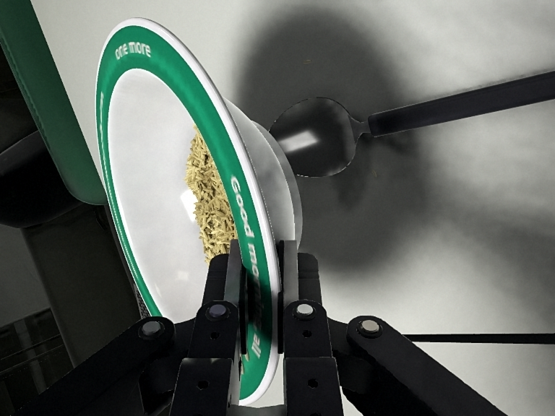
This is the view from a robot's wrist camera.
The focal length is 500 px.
Question: Guess how far point column 498, row 58 is from the lens. (in centimetres)
Answer: 19.0 centimetres

Question: Q: distance between the metal spoon at column 318, row 138 and point column 98, row 415? (in centimetres)
Answer: 19.4 centimetres

Question: Depth to the metal spoon at column 318, row 138, please. (in centimetres)
Answer: 28.0 centimetres

Question: Which one is more in the foreground, point column 522, row 162 or point column 330, row 268?
Answer: point column 522, row 162

